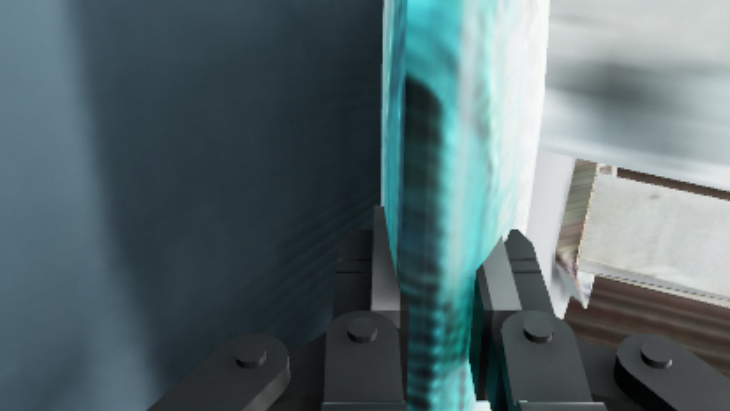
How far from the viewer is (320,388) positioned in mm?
135

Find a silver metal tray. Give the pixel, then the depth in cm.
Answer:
[584, 193], 75.3 cm

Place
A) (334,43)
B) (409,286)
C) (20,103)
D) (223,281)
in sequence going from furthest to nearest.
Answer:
(334,43), (223,281), (409,286), (20,103)

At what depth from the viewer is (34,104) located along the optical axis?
0.394ft

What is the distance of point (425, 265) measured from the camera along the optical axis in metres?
0.144

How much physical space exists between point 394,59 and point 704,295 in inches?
27.28

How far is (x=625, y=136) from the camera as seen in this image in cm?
42.8

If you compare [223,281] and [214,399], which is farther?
[223,281]

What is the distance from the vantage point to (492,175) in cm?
14.7

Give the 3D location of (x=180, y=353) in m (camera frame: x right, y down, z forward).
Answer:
(-0.038, 0.031, 0.173)

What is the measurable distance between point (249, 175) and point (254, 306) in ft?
0.114

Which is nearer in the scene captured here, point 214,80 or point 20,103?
point 20,103

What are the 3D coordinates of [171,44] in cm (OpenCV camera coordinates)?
(-3.4, -2.9, 14.8)

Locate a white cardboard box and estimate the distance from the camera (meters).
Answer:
(669, 254), 0.740 meters

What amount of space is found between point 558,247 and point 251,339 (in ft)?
2.135

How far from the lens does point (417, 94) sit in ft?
0.416

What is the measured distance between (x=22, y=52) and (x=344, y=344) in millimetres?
66

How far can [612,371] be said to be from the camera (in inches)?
5.41

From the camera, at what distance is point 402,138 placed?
0.437ft
